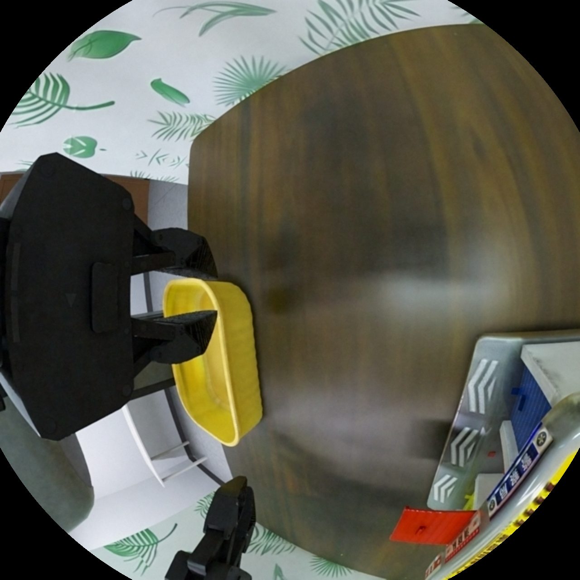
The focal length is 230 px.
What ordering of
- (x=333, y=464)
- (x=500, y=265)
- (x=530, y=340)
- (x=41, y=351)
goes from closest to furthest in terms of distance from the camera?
(x=41, y=351) < (x=530, y=340) < (x=500, y=265) < (x=333, y=464)

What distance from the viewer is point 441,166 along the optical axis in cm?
14.5

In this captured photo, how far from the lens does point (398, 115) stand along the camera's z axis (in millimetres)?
156

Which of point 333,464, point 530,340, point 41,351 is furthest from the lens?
point 333,464

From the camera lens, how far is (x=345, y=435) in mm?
228

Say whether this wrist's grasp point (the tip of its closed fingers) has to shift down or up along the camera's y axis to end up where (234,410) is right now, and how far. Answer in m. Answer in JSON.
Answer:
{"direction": "down", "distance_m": 0.143}

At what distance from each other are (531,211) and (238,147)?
0.361 meters

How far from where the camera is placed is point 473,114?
0.367 feet

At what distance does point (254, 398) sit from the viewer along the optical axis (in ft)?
0.934

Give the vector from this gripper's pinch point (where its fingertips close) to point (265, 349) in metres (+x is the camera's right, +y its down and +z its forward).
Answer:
(0.038, 0.073, 0.092)

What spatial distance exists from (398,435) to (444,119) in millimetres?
316

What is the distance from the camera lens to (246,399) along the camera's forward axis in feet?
0.885

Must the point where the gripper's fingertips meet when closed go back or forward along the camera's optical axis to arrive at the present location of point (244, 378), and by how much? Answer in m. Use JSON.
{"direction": "forward", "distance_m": 0.071}

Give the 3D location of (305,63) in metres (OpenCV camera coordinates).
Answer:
(0.021, -0.309, 0.200)

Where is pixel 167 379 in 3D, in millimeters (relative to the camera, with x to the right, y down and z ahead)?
(-236, 173, 373)

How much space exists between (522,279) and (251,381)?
318mm

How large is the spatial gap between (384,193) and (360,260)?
0.220 feet

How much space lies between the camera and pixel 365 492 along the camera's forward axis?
21.3 centimetres

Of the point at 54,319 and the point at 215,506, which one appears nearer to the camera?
the point at 54,319

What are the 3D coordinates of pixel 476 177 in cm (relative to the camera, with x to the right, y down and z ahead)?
(15.5, -9.3, 12.8)

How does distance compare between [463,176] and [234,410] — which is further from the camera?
[234,410]

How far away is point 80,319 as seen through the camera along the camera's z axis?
0.046 meters

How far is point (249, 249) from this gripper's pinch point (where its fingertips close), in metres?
0.108

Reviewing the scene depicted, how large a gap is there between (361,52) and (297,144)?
0.517ft

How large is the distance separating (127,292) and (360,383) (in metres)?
0.218

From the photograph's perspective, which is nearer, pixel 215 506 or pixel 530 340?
pixel 530 340

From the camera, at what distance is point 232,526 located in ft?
0.431
